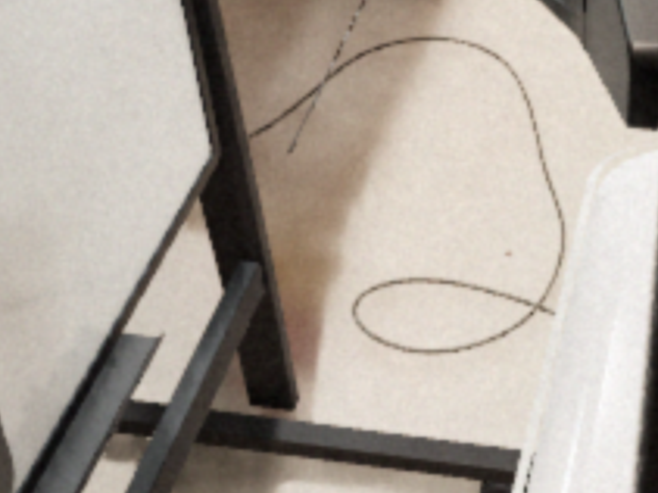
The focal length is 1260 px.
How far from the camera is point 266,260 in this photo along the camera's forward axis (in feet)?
4.00

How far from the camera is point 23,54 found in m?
0.78

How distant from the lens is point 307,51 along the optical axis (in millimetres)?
2067

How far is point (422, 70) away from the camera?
199.1cm

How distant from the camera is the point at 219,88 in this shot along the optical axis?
1059 mm

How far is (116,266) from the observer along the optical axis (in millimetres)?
929

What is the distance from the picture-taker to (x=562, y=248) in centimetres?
160.9
